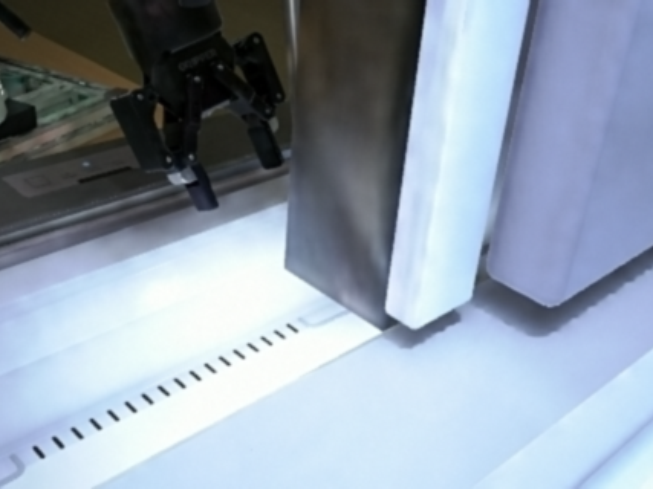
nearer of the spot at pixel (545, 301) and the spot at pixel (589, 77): the spot at pixel (589, 77)
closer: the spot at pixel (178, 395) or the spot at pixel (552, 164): the spot at pixel (552, 164)
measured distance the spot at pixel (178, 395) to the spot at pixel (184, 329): 0.056 metres
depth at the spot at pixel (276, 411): 0.410 metres
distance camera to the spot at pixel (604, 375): 0.456 metres
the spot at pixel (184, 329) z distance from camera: 0.716 metres
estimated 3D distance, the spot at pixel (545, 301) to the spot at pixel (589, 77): 0.130 metres
